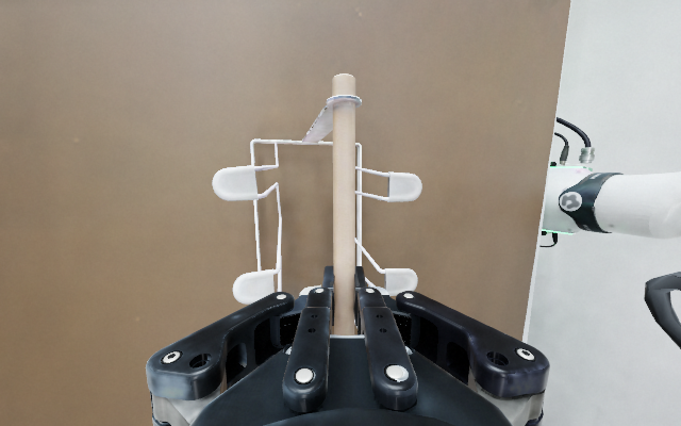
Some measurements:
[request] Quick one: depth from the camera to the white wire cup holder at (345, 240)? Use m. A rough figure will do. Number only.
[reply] 0.14
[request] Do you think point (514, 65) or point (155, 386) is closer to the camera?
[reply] point (155, 386)
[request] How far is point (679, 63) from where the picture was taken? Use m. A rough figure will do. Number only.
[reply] 0.69
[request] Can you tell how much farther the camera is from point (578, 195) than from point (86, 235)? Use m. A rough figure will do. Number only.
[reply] 0.21
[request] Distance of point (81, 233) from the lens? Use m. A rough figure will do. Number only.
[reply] 0.27
